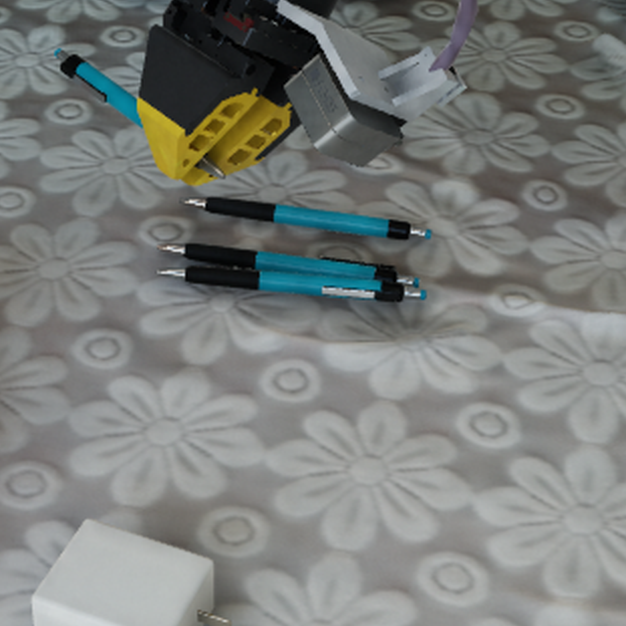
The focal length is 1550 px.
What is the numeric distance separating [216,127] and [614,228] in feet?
0.843

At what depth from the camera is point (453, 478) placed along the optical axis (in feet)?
2.345

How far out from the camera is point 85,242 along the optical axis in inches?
33.27

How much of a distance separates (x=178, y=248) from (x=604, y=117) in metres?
0.297

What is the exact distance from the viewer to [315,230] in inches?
33.94

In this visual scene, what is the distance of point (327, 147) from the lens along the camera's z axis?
26.75 inches

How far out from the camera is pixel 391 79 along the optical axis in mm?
704

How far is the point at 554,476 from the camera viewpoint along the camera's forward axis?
28.30 inches

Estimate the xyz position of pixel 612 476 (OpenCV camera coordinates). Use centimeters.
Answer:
(13.6, 7.4, 72.1)

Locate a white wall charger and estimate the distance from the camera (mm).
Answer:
(143, 600), 612 mm

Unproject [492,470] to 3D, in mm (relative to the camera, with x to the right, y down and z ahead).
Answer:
(82, 72, 721)

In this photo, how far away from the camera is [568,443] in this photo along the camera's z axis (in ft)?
2.417

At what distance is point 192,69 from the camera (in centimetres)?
71.9
